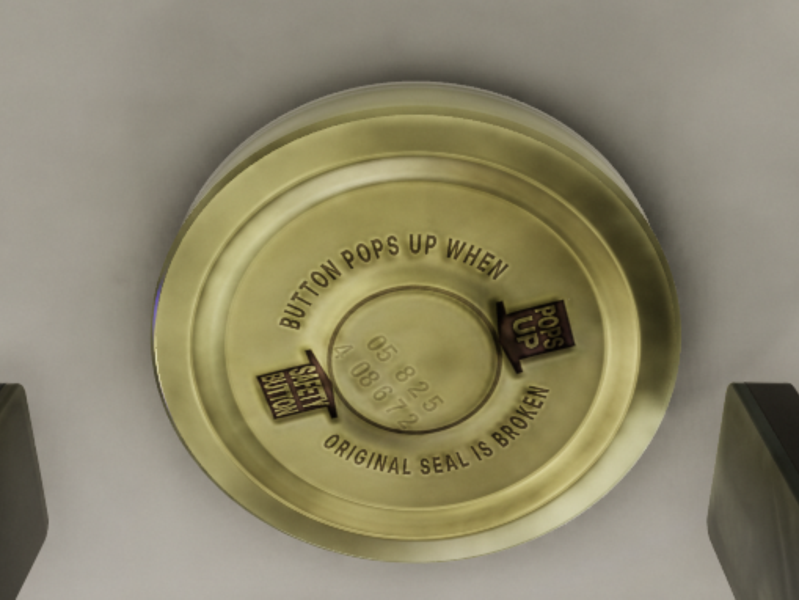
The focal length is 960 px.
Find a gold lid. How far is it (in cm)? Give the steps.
Pixel: (390, 379)
Edge pixels: (151, 322), (681, 322)
Size in pixels = 681 - 151 = 530 px
Real size ≈ 6.4 cm
Distance from the camera = focal length * real size / size in pixels = 960 * 6.4 / 530 = 11.6 cm
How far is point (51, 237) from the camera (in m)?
0.124
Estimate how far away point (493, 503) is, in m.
0.128
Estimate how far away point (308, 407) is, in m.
0.122
